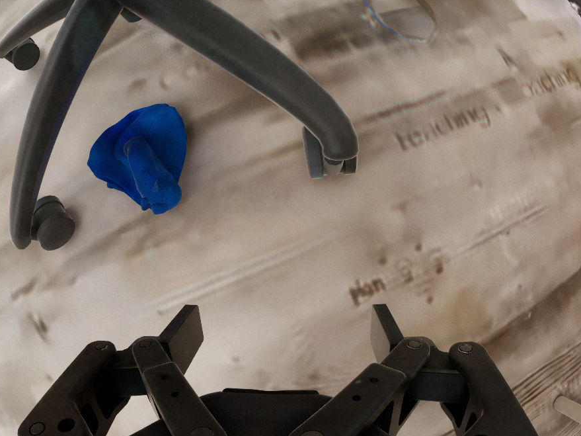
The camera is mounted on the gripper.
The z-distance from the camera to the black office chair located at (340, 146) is 26.7 centimeters.
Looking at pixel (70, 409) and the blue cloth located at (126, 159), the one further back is the blue cloth located at (126, 159).
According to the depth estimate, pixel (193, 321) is 14.1 centimeters from the camera.
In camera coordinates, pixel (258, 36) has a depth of 25.2 centimeters.
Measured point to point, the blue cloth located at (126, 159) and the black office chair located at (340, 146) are 24.2 centimeters apart.
